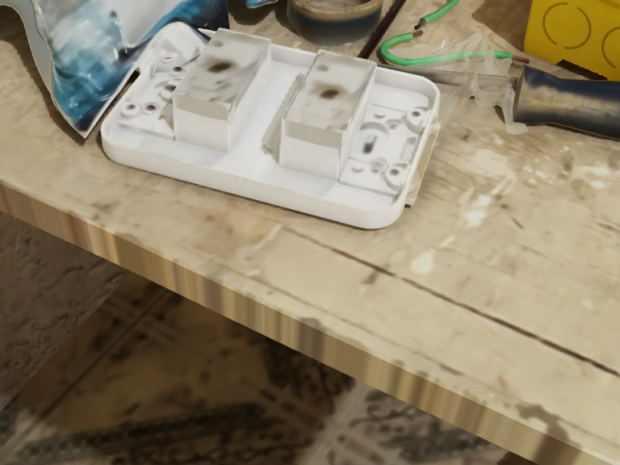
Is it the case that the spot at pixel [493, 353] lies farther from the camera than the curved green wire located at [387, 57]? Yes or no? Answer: no
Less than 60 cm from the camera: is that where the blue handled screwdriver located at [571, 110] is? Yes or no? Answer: yes
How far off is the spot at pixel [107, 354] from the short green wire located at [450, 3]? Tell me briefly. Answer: Around 87 cm, point to point.
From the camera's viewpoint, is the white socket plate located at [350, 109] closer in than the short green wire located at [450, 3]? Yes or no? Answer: yes
